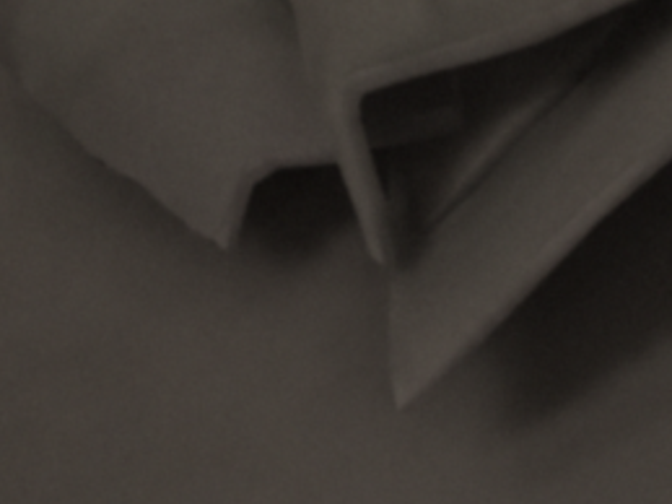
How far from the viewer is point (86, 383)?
19.32 inches

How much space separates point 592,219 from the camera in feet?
1.405

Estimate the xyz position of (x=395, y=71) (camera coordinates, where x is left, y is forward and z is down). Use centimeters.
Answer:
(-0.5, 43.8, -1.6)

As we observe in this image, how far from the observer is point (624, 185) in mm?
427

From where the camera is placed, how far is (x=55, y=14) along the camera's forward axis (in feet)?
1.677

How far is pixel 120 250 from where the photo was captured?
50.6 cm

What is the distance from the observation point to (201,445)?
0.472 meters

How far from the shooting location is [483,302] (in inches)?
17.04

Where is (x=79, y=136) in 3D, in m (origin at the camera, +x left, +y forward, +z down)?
(0.026, 0.506, -0.012)

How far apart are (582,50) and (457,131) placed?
1.8 centimetres

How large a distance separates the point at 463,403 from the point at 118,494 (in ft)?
0.128

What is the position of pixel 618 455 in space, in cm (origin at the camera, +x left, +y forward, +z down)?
(-2.5, 43.6, 1.8)

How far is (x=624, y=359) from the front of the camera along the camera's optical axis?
446 millimetres

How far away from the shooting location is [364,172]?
1.459ft
